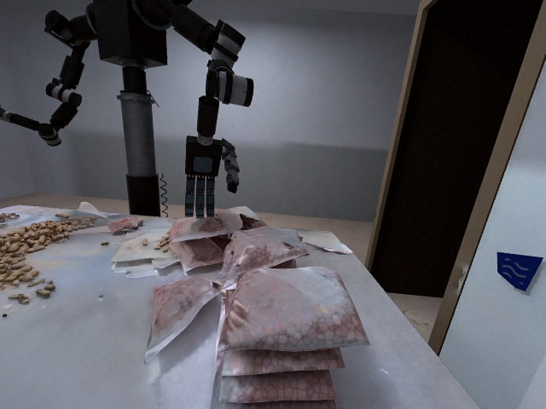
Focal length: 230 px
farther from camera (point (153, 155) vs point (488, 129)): point (488, 129)
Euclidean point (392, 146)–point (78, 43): 6.4 feet
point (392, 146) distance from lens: 5.2 feet
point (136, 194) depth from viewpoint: 4.0 feet
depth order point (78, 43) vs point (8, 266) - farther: point (78, 43)
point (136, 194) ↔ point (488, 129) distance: 7.4 feet
